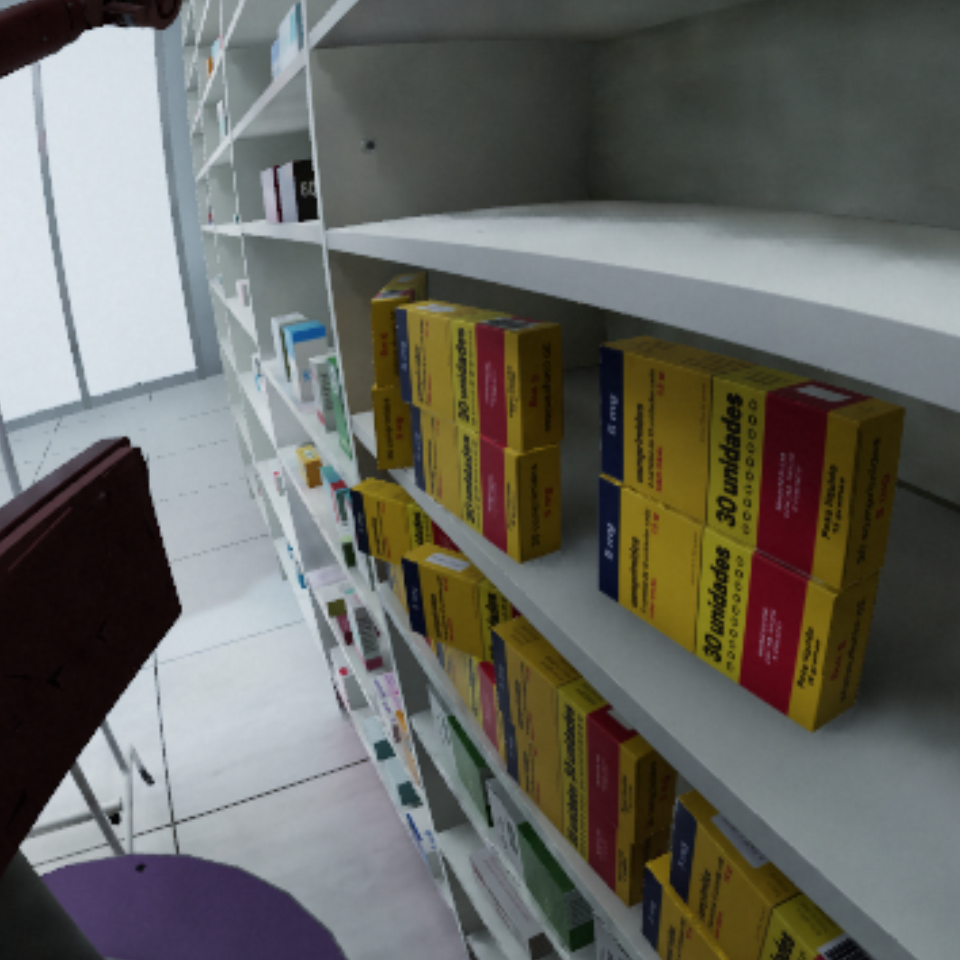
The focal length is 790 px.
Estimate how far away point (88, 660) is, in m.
0.063
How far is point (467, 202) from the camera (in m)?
0.557
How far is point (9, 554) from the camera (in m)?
0.053
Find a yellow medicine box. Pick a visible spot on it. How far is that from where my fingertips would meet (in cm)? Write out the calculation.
Where the fingertips would meet: pixel (584, 524), depth: about 7.9 cm
Yellow medicine box: pixel (663, 405), depth: about 26.7 cm
Forward = object depth - fingertip depth = 26.7 - 7.9 = 18.8 cm
Right of the fingertips: about 2.5 cm
Down from the fingertips: about -4.4 cm
Straight-line distance = sqrt(forward^2 + right^2 + down^2) = sqrt(18.8^2 + 2.5^2 + (-4.4)^2) = 19.5 cm
